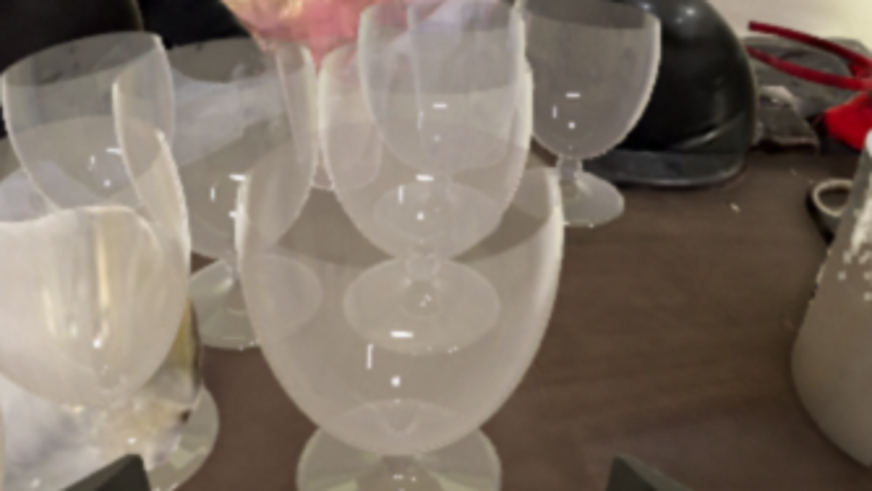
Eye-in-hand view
Prompt: What is the depth gap between the gripper fingertips and the clear goblet located at (366, 343), along the approach direction only?
Response: That'd be 0.6 in.

Prompt: Distance the end effector must still advance to draw level with the curled white sheet located at (865, 332)?
Response: Approx. 2.7 in.

Prompt: Does the hand's line of travel pass the spot at (225, 369) at a distance of 2 in or less? Answer yes or no.
Response: no

